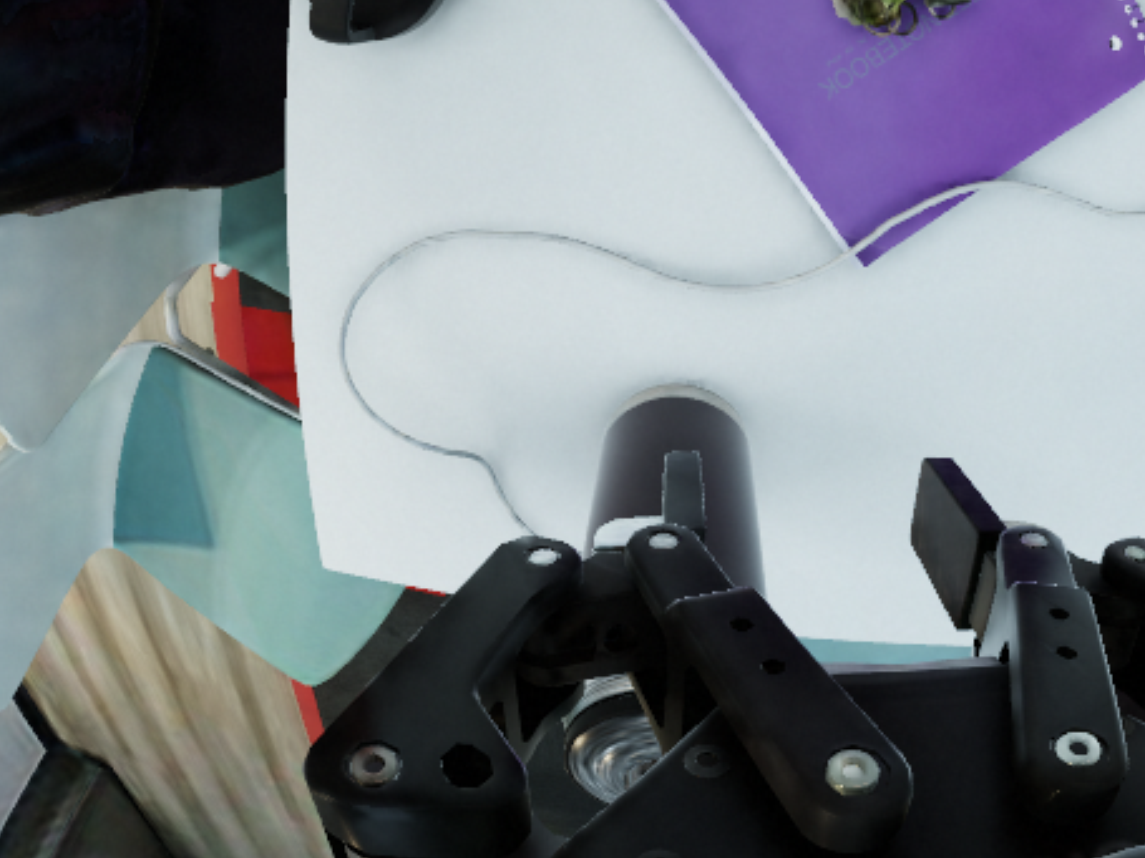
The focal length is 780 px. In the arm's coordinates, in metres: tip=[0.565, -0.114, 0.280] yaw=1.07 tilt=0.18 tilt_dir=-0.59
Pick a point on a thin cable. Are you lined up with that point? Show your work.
Thin cable: pixel (1131, 215)
Going straight down, the gripper lands at: (740, 195)
Gap right in the picture ~ 0.220 m
Gap up in the picture ~ 0.010 m, after correcting for the viewing angle (in raw pixels, the point is below the landing spot)
Picture right, in the arm's axes = (cos(yaw), sin(yaw)) = (cos(1.07), sin(1.07)) = (0.480, 0.877)
Picture up, in the arm's axes = (-sin(yaw), cos(yaw)) = (-0.877, 0.480)
Move = gap right * picture right + gap up * picture up = 0.220 * (0.480, 0.877) + 0.010 * (-0.877, 0.480) = (0.097, 0.198) m
New position = tip + move = (0.565, -0.114) + (0.097, 0.198) = (0.662, 0.084) m
Distance to move = sqrt(0.097**2 + 0.198**2) = 0.220 m
Lined up (within 0.02 m)? 0.220 >= 0.02, so no
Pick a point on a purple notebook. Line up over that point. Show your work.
Purple notebook: pixel (841, 106)
Going straight down, the gripper lands at: (740, 195)
Gap right in the picture ~ 0.044 m
Gap up in the picture ~ 0.050 m
Picture right, in the arm's axes = (cos(yaw), sin(yaw)) = (cos(1.07), sin(1.07)) = (0.480, 0.877)
Picture up, in the arm's axes = (-sin(yaw), cos(yaw)) = (-0.877, 0.480)
Move = gap right * picture right + gap up * picture up = 0.044 * (0.480, 0.877) + 0.050 * (-0.877, 0.480) = (-0.023, 0.063) m
New position = tip + move = (0.565, -0.114) + (-0.023, 0.063) = (0.542, -0.051) m
Distance to move = sqrt((-0.023)**2 + 0.063**2) = 0.067 m
Lined up already (within 0.02 m)? 0.067 >= 0.02, so no
